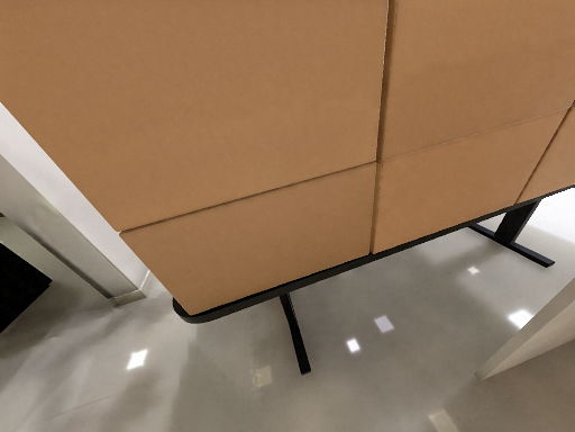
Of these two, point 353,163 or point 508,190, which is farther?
point 508,190

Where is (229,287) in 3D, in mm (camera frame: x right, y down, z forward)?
(-101, 125, 321)

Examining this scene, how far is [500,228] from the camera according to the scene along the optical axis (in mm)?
1191

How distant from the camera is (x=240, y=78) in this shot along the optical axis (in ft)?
0.598

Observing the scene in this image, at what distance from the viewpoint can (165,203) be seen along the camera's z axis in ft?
0.740

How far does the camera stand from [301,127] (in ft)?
0.720

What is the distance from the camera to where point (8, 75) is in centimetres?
14.7

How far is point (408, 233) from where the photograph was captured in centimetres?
36.8

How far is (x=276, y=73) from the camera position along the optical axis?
0.187 metres

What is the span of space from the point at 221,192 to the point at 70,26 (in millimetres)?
172

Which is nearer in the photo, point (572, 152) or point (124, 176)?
point (124, 176)

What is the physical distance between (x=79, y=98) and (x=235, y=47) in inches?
5.74

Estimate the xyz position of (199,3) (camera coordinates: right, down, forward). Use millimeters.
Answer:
(-73, -175, 152)

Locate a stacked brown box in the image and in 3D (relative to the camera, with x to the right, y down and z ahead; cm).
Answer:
[246,260], at (-6.7, 7.2, 29.9)

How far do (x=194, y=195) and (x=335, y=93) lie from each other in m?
0.206

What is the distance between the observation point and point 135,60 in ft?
0.522

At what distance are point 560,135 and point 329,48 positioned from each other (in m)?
0.487

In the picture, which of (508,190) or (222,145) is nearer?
(222,145)
